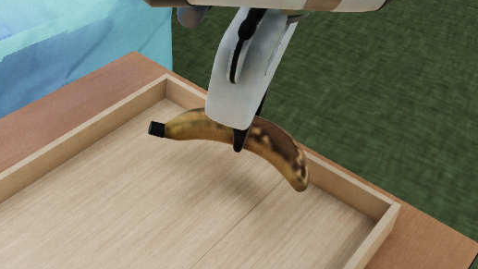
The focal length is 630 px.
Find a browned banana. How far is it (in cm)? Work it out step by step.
Pixel: (285, 152)
Edge pixels: (271, 164), (292, 136)
Apparent size = sqrt((292 - 271)^2 + (164 - 136)^2) = 35 px
True size ≈ 3.3 cm
Depth = focal length * true size / apparent size = 630 * 3.3 / 35 = 59.4 cm
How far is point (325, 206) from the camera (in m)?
0.626
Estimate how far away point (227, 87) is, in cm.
45.3
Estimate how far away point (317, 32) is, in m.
1.849
